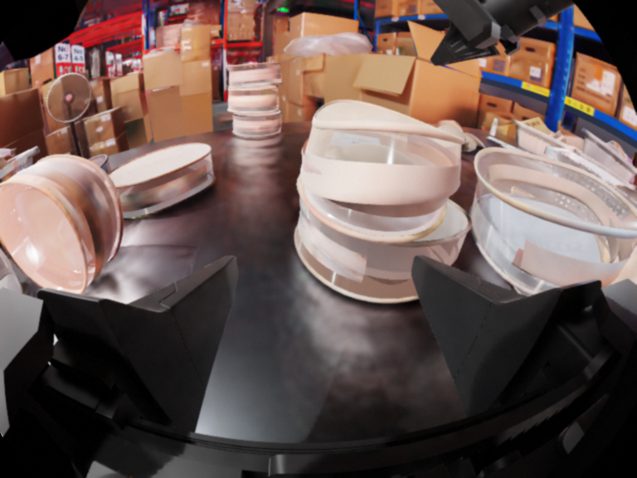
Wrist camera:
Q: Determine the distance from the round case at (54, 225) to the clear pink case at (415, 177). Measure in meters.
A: 0.255 meters
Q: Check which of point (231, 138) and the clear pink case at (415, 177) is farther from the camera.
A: point (231, 138)
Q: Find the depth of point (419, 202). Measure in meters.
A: 0.132 meters
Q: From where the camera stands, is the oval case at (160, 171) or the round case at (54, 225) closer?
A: the round case
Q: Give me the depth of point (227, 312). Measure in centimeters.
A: 9.4 centimeters
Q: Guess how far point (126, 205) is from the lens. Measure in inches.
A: 10.3 inches
